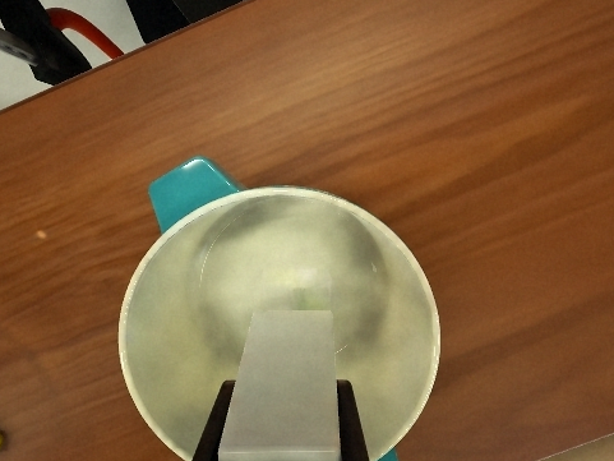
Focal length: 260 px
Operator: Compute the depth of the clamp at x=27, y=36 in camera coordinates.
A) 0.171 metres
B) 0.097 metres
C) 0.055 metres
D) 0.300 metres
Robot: A) 0.171 metres
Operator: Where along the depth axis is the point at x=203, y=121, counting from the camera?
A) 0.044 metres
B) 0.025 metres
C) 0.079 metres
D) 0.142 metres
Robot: D) 0.142 metres
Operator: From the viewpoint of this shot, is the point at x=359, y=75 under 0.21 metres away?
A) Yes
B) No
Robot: A) Yes
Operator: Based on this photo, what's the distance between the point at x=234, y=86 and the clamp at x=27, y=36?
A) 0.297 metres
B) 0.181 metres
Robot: B) 0.181 metres
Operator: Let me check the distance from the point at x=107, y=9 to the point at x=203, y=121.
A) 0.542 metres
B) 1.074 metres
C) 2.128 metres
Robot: B) 1.074 metres
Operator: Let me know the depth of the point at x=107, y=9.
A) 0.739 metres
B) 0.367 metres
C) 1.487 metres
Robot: A) 0.739 metres
